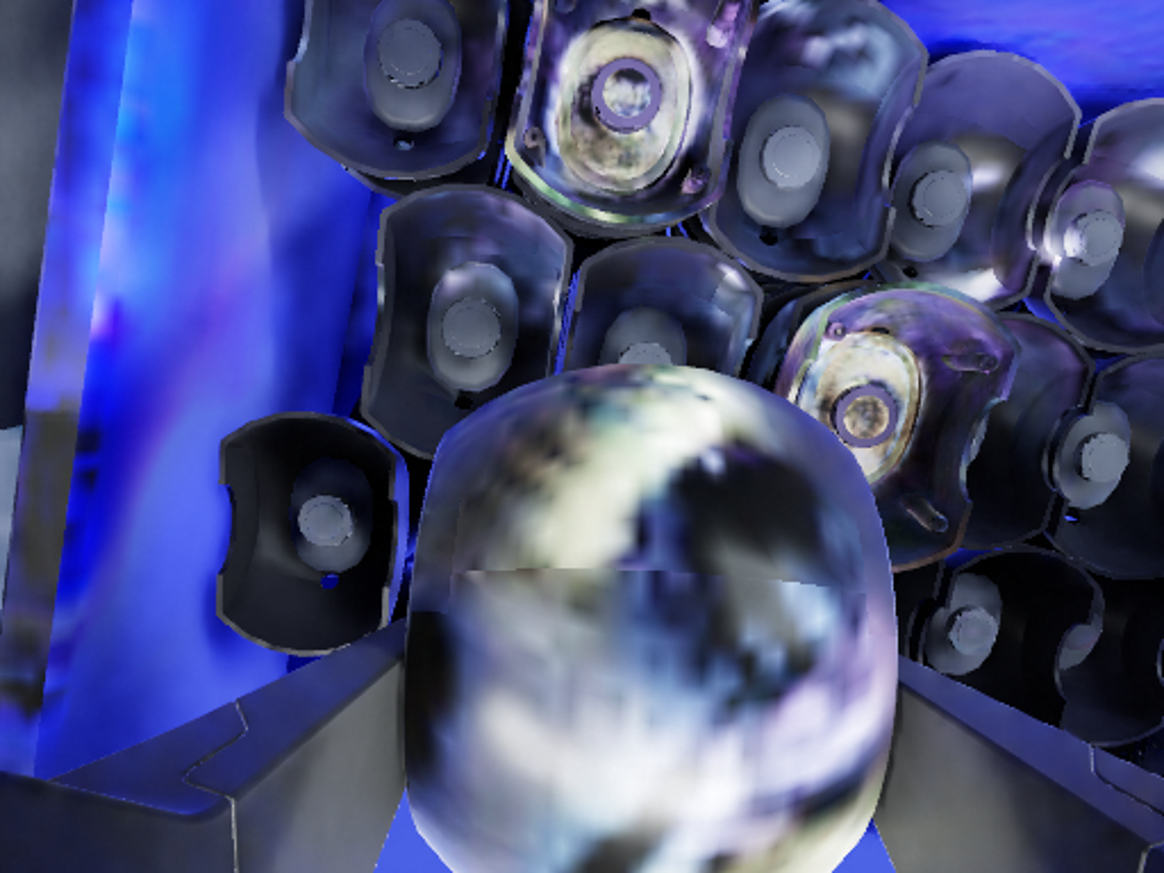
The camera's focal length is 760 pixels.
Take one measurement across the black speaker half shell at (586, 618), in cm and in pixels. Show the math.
Actual size ≈ 5.6 cm
Edges: (407, 618), (895, 618)
Size in the image = 895 - 407 = 488 px
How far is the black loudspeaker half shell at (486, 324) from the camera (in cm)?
23.8
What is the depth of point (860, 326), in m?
0.24
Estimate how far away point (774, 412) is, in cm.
9.5
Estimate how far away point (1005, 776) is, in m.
0.07
